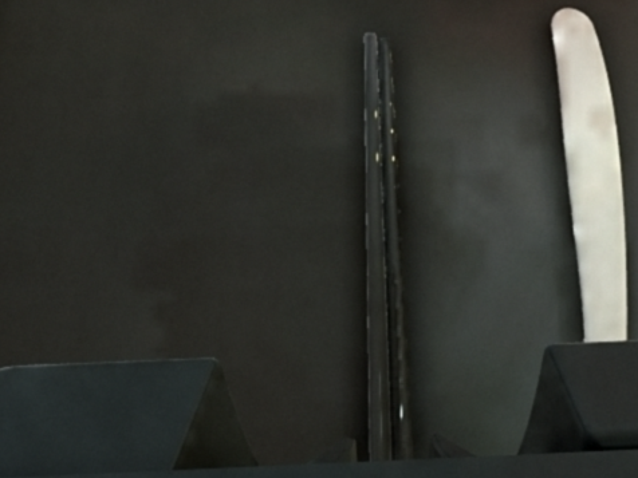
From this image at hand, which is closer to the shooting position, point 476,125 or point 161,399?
point 161,399

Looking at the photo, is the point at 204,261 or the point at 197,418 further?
the point at 204,261

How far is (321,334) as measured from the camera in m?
0.195

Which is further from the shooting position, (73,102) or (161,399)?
(73,102)

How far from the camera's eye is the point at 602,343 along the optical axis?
0.049m

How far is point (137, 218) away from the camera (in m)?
0.204

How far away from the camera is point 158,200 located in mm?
204

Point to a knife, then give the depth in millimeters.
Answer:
(603, 305), 180 millimeters

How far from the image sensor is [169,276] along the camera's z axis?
0.663ft

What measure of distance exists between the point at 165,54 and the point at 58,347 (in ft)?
0.315

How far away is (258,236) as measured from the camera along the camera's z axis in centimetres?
19.9

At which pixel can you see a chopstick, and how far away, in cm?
(398, 437), 18.4 cm

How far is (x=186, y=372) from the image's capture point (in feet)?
0.170

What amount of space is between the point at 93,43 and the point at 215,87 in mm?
43

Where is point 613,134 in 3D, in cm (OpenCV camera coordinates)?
(9.0, -3.2, 18.3)

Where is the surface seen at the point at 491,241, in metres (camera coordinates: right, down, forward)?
(0.053, 0.001, 0.189)

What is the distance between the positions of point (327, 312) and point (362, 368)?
20mm

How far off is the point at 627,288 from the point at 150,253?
0.146 m

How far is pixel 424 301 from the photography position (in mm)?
191
